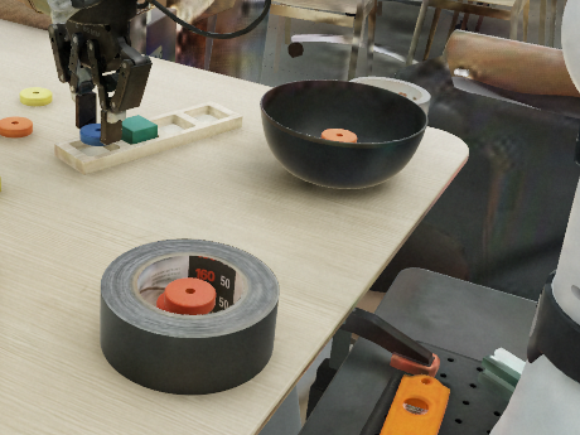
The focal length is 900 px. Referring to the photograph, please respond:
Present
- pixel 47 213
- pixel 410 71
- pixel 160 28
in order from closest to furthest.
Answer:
pixel 47 213
pixel 410 71
pixel 160 28

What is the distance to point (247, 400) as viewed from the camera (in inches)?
23.93

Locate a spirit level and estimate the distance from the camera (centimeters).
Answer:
(414, 428), 68.9 centimeters

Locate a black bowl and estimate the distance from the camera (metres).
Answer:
[317, 106], 0.988 metres

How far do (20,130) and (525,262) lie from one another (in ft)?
2.153

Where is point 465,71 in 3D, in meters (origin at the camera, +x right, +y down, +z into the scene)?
(0.274, -0.229, 1.414)

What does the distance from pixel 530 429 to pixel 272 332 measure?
181 millimetres

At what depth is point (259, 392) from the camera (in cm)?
61.6

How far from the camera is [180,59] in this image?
5.318ft

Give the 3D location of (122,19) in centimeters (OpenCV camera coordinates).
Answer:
(-15.4, -18.2, 81.3)

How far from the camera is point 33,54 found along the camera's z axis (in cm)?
116.1

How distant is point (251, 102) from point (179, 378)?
54.6 cm

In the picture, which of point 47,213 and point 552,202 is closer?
point 47,213

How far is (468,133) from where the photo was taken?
50.31 inches

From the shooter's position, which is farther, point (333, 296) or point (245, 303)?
point (333, 296)

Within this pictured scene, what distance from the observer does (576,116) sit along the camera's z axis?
4.403 ft

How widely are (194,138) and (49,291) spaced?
31.8 centimetres

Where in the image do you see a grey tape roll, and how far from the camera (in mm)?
(188, 361), 590 mm

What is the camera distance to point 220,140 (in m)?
0.977

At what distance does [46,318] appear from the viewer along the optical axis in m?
0.663
